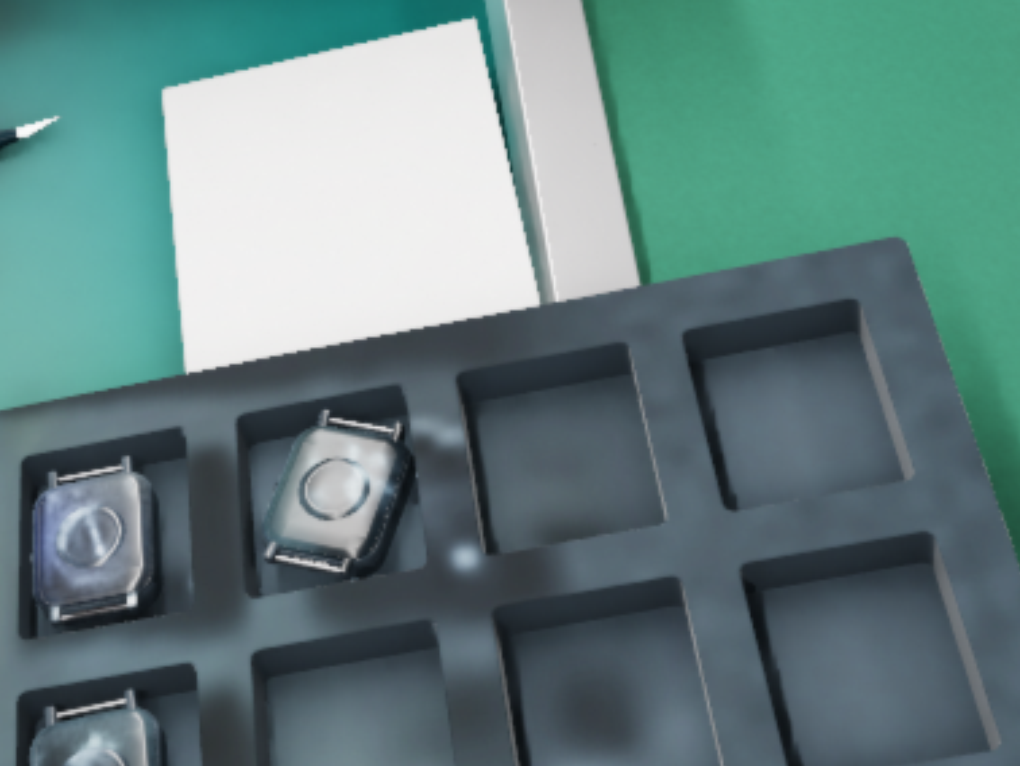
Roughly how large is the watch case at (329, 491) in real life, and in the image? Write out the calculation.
True span ≈ 4.0 cm
Edges: (281, 475), (401, 515)
Apparent span = √((401 - 281)² + (515 - 475)²) = 126 px
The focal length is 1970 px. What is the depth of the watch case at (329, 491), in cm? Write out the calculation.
Depth = focal length · true span / apparent span = 1970 · 4.0 / 126 = 62.5 cm
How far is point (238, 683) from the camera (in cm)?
56.0
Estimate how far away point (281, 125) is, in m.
0.729
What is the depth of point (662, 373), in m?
0.593
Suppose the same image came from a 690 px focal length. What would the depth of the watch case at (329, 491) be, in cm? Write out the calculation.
Depth = focal length · true span / apparent span = 690 · 4.0 / 126 = 21.9 cm
